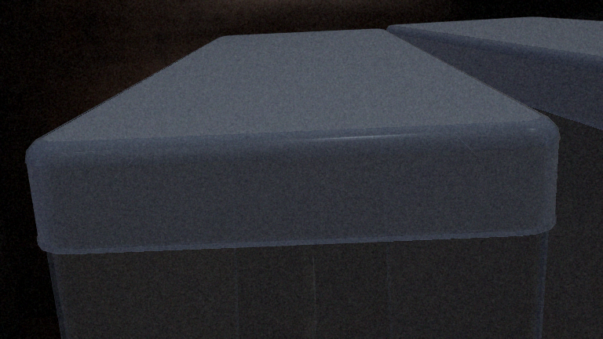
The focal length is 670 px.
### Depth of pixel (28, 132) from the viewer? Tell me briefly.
Estimated at 0.356 metres.

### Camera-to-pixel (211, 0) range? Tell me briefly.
Roughly 0.358 metres.

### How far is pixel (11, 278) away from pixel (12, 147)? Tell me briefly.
Roughly 0.073 metres in a straight line.

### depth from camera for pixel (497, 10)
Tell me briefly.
I'd estimate 0.382 metres.

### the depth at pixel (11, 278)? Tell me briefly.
The depth is 0.370 metres.

